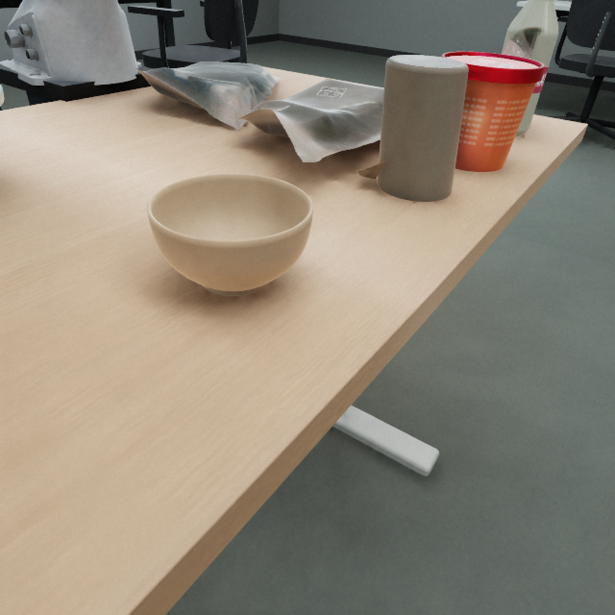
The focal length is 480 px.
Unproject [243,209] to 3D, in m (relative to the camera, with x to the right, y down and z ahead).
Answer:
(-0.046, -0.070, 0.344)

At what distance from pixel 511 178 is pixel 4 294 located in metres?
0.47

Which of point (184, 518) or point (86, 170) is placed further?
point (86, 170)

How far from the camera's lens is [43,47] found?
0.66m

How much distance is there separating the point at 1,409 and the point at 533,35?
638 millimetres

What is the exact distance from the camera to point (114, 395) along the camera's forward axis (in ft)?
0.77

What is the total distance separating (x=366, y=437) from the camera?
1110mm

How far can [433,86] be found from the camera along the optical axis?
0.38m

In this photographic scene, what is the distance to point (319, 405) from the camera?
0.23m

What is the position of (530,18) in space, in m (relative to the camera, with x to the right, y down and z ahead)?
(0.258, -0.334, 0.558)

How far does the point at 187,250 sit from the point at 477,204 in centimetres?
29.6

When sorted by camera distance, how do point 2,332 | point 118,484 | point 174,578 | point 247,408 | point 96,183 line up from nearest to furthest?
point 174,578 → point 118,484 → point 247,408 → point 2,332 → point 96,183

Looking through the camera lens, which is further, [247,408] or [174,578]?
[247,408]

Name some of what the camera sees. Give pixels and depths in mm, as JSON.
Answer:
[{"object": "dark grey plastic bag", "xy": [217, 97], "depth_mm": 611}, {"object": "beige bowl", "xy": [233, 210], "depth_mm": 344}]

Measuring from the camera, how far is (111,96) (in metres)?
0.70

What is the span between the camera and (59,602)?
159 millimetres

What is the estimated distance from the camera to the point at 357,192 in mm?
455

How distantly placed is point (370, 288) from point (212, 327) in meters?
0.11
